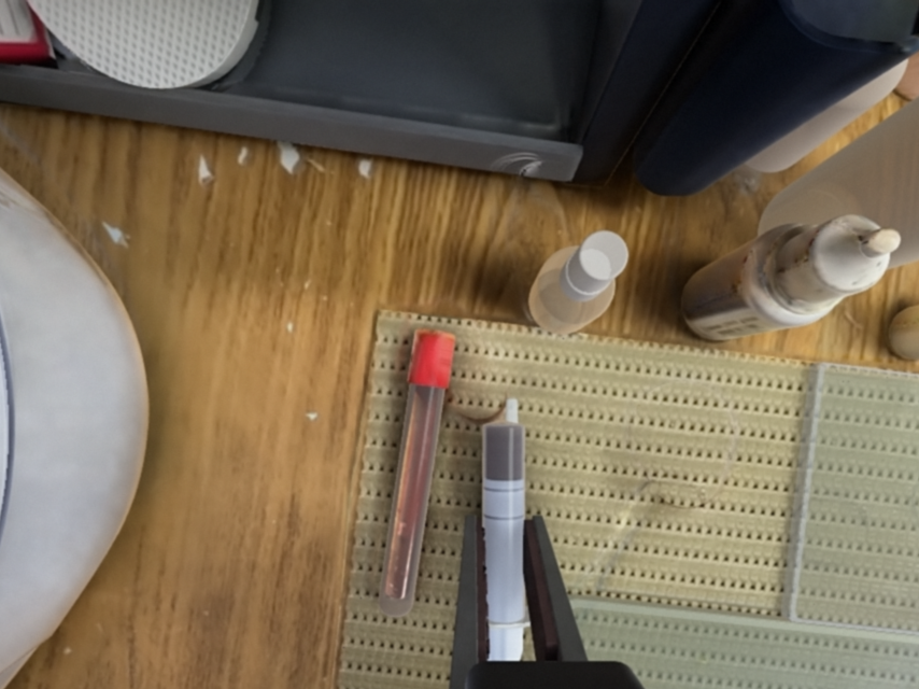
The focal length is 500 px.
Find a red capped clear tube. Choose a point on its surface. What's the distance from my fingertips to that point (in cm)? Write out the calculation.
Where the fingertips would meet: pixel (503, 542), depth ≈ 17.2 cm
Red capped clear tube: pixel (404, 511), depth ≈ 17.7 cm
Ahead = object depth - fingertip depth = 17.7 - 17.2 = 0.5 cm
Right of the fingertips ≈ -3.5 cm
Down from the fingertips ≈ -0.9 cm
Straight-line distance = sqrt(ahead^2 + right^2 + down^2) = sqrt(0.5^2 + (-3.5)^2 + (-0.9)^2) = 3.6 cm
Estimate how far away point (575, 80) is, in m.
0.166
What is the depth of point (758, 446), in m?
0.191
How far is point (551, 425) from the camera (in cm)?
19.1
